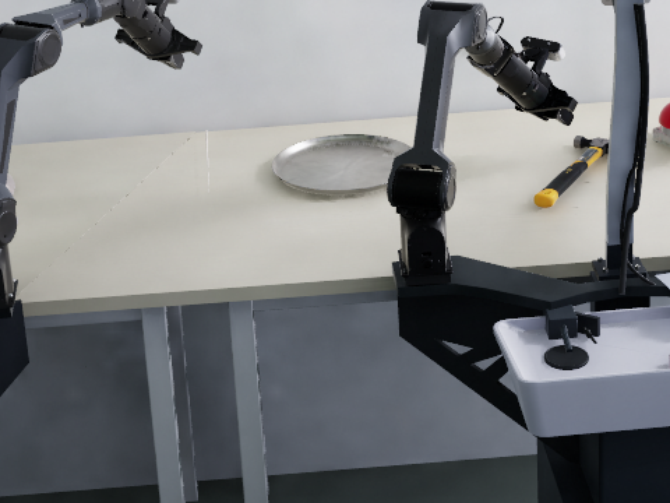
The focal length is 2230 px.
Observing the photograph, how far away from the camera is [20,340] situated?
139.67 inches

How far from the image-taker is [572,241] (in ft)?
11.964

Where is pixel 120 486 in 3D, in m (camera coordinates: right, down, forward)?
(-0.431, 0.473, 4.486)

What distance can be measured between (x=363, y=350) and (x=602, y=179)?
0.734 meters

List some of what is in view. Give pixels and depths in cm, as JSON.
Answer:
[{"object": "hammer", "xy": [582, 164], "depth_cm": 388.5}, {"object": "silver metal plate", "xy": [323, 162], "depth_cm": 400.4}]

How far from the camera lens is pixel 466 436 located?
176.68 inches

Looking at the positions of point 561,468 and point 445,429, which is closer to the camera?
point 561,468

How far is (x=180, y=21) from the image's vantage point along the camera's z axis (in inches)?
160.99

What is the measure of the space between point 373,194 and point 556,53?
1.304 ft

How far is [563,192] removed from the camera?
3.805 meters

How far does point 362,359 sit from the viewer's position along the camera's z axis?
173.26 inches

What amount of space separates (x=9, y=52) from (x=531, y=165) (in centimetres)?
100.5

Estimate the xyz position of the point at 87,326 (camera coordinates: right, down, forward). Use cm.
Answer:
(-48.1, 14.5, 433.3)

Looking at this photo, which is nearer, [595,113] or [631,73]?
[631,73]

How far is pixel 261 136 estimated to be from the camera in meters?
4.143

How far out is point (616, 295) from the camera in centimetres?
343.5

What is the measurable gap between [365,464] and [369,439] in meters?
0.058
